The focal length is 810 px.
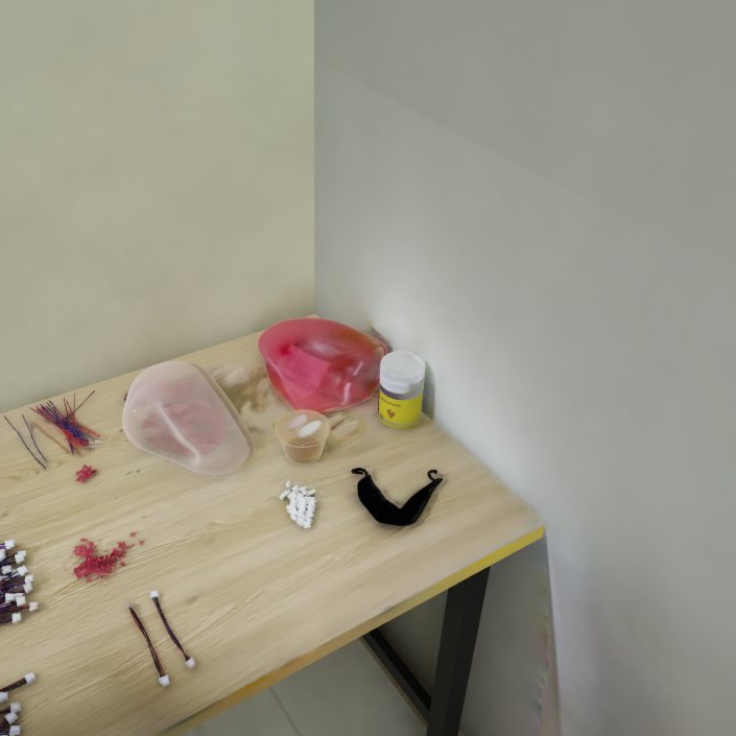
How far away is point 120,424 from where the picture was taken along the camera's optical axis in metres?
1.248

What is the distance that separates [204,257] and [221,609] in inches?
23.17

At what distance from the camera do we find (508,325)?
105.0 cm

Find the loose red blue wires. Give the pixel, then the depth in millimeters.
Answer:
(75, 430), 1220 millimeters

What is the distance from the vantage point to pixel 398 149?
1.136 meters

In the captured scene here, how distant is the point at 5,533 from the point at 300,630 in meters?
0.418

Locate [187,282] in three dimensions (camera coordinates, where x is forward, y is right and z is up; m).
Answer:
(1.329, -0.296, 0.140)

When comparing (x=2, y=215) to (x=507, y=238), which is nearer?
(x=507, y=238)

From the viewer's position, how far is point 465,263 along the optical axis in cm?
108.8

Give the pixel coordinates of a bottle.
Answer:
(404, 402)

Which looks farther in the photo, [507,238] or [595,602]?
[595,602]

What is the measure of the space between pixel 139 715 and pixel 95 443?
0.460 m

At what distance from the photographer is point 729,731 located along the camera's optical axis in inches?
36.98

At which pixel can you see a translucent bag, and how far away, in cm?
(177, 401), 112.5 cm

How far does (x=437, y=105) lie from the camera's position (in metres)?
1.035

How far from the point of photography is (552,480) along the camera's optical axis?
1.072 meters

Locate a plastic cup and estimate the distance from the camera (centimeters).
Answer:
(297, 426), 118.3 centimeters

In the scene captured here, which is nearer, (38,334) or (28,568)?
(28,568)

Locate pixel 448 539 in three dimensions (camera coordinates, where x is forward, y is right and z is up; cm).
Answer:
(108.7, 10.7, -22.9)

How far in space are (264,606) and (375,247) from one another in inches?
22.44

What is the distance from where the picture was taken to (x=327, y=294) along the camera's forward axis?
4.776ft
